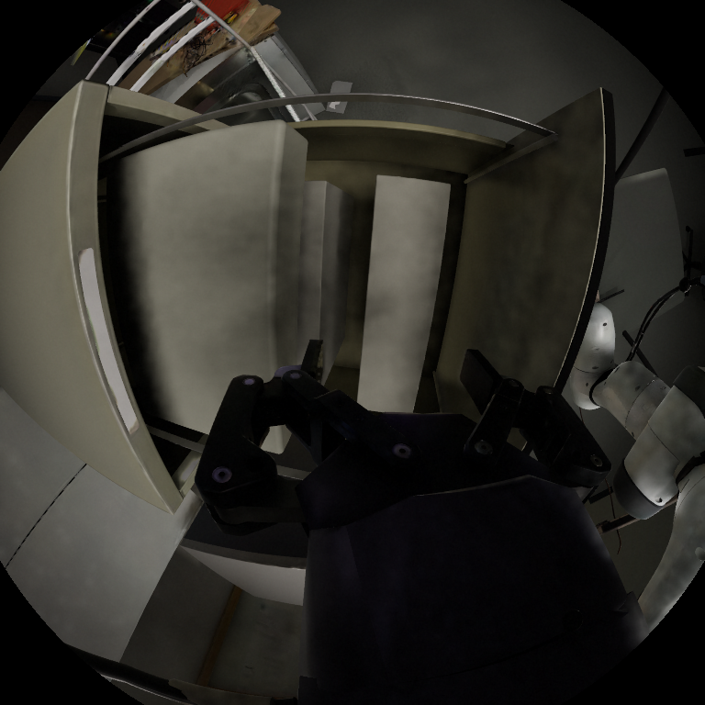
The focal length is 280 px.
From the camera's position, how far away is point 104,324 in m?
0.142

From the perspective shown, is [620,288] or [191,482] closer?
[191,482]

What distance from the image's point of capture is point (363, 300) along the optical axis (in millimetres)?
424

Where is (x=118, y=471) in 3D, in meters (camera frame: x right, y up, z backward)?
(-0.247, -0.126, -0.207)

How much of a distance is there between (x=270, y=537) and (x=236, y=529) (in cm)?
61.7

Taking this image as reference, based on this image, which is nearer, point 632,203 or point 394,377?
point 394,377

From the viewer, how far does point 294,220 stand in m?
0.205

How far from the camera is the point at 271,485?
7.0 centimetres

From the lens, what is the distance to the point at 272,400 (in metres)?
0.109

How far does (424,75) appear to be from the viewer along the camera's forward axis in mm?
1074

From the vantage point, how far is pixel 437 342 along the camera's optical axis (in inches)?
17.16

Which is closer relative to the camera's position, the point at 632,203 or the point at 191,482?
the point at 191,482

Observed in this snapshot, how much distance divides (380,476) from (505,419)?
0.162 feet

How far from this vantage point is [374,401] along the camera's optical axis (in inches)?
11.63

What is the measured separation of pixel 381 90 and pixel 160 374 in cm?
187.4

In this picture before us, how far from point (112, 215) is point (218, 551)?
71.9 cm

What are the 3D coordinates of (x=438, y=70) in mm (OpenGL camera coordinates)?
(521, 1713, -1037)

